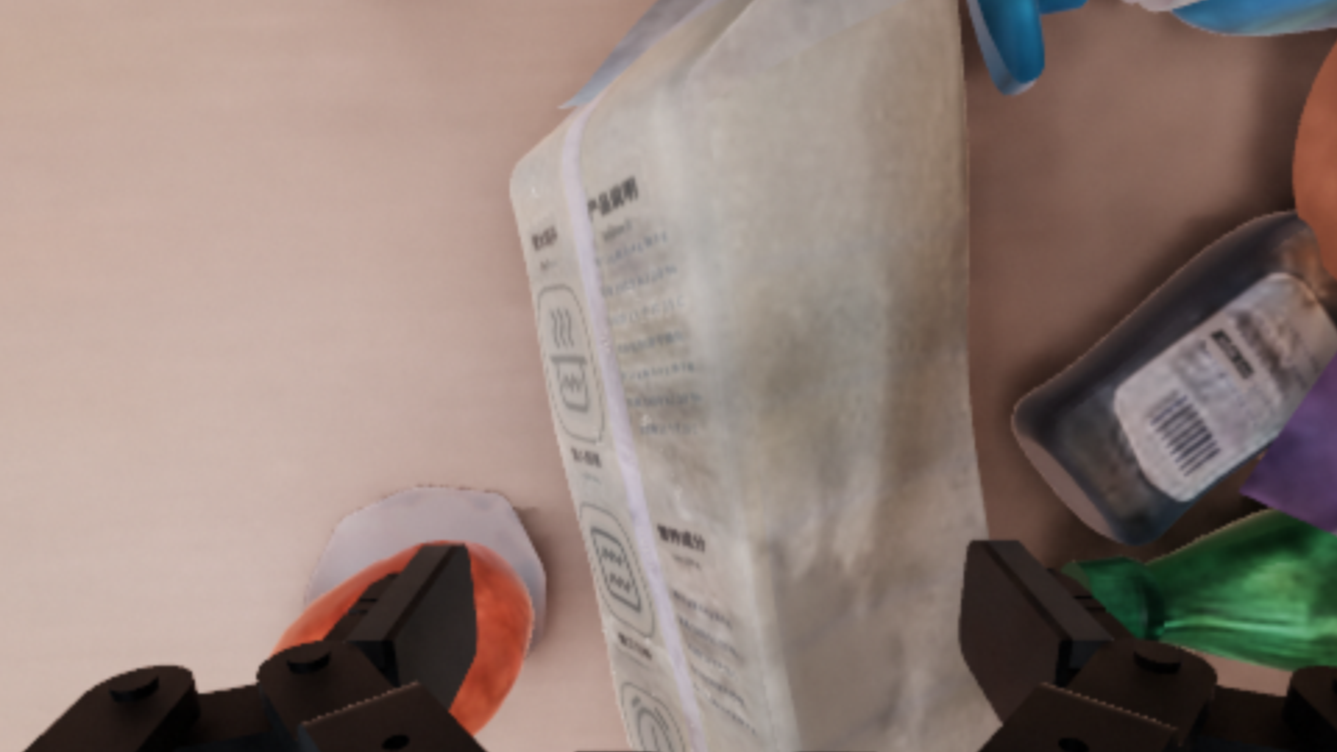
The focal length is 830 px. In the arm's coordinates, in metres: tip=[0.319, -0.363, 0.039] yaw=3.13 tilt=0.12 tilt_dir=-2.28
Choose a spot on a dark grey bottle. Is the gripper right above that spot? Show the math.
Dark grey bottle: pixel (1246, 291)
Spot straight below the gripper: (697, 520)
Error right in the image ≈ 0.169 m
Error up in the image ≈ 0.046 m
Image right, in the arm's axes = (cos(yaw), sin(yaw)) = (cos(3.13), sin(3.13)) = (-1.000, 0.012)
Image up, in the arm's axes = (-sin(yaw), cos(yaw)) = (-0.012, -1.000)
Move = error right × image right + error up × image up = 0.169 × (-1.000, 0.012) + 0.046 × (-0.012, -1.000) = (-0.170, -0.044) m
New position = tip + move = (0.319, -0.363) + (-0.170, -0.044) = (0.149, -0.407) m
Length of the move = √((-0.170)² + (-0.044)²) = 0.176 m
Lined up (within 0.02 m)? 0.176 ≥ 0.02, so no
